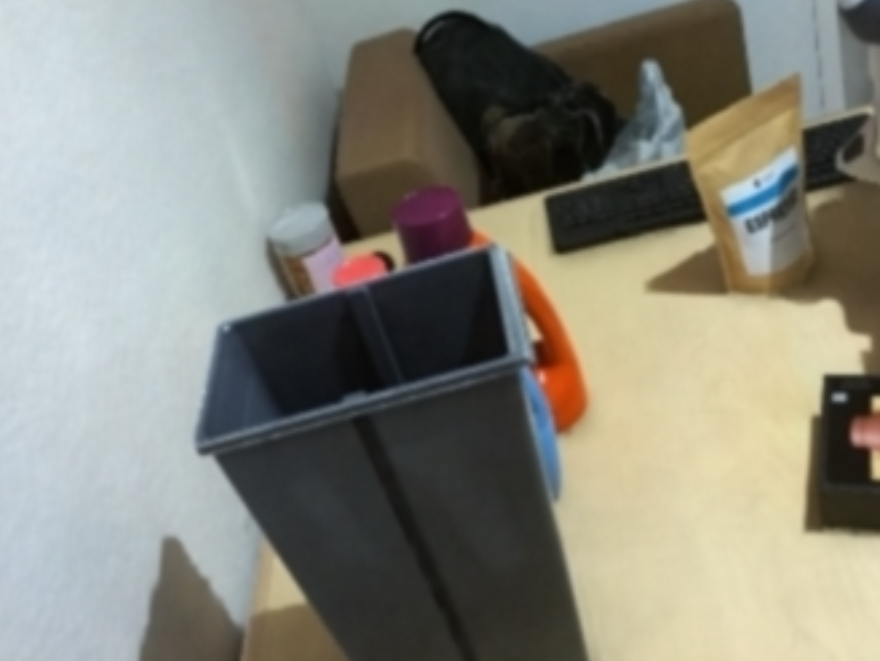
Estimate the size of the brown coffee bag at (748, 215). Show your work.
Real span ≈ 22.6 cm
Opposite edges: (741, 99), (754, 294)
Span in the image = √((754 - 741)² + (294 - 99)²) = 195 px
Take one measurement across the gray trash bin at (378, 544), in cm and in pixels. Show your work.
Real span ≈ 21.0 cm
Opposite edges: (257, 524), (545, 460)
Span in the image = √((545 - 257)² + (524 - 460)²) = 295 px
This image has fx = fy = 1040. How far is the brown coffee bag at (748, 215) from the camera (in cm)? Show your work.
Depth = focal length · real span / span in the image = 1040 · 22.6 / 195 = 120.5 cm
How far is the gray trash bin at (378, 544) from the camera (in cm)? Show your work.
Depth = focal length · real span / span in the image = 1040 · 21.0 / 295 = 74.0 cm
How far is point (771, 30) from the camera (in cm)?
216.8
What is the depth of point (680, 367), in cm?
113.5
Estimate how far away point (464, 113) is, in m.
1.917
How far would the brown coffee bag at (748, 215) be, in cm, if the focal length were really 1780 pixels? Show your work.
Depth = focal length · real span / span in the image = 1780 · 22.6 / 195 = 206.3 cm
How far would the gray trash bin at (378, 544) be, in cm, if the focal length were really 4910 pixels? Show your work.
Depth = focal length · real span / span in the image = 4910 · 21.0 / 295 = 349.5 cm
